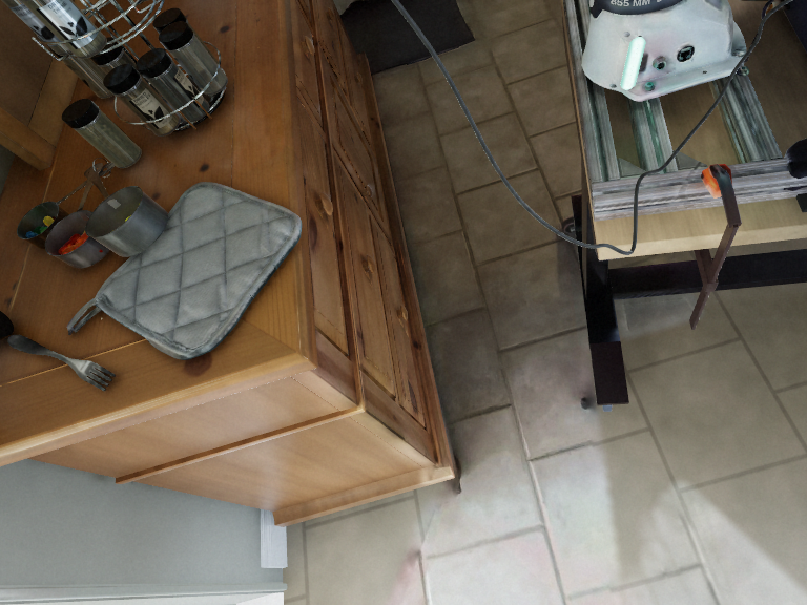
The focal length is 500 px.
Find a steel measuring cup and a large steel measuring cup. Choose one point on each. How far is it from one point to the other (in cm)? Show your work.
Steel measuring cup: at (84, 256), depth ≈ 63.9 cm
Large steel measuring cup: at (141, 227), depth ≈ 61.7 cm
Difference in the image plane ≈ 9.4 cm
Depth difference = 63.9 - 61.7 = 2.2 cm
Total distance = sqrt(difference in the image plane^2 + depth difference^2) = sqrt(9.4^2 + 2.2^2) = 9.7 cm
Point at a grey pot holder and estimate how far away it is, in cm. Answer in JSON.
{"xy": [202, 306], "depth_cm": 56.5}
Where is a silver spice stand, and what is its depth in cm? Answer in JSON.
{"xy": [76, 39], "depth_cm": 59.8}
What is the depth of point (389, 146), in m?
1.938
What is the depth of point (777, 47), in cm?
77.3
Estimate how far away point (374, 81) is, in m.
2.154
